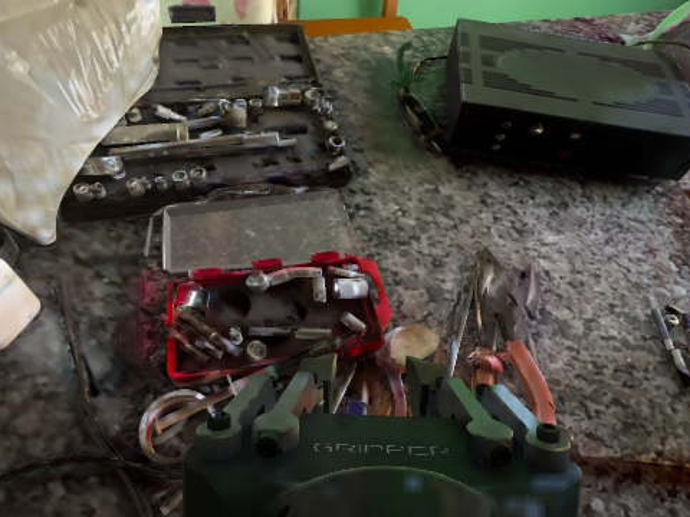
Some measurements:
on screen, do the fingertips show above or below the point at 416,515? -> Above
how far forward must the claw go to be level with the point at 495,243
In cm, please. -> 24 cm
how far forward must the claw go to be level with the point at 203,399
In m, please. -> 0.09 m
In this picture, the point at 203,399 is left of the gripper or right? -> Left
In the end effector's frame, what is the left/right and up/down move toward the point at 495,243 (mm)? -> 124 mm right, 35 mm up
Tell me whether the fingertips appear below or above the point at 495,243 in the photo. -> Below
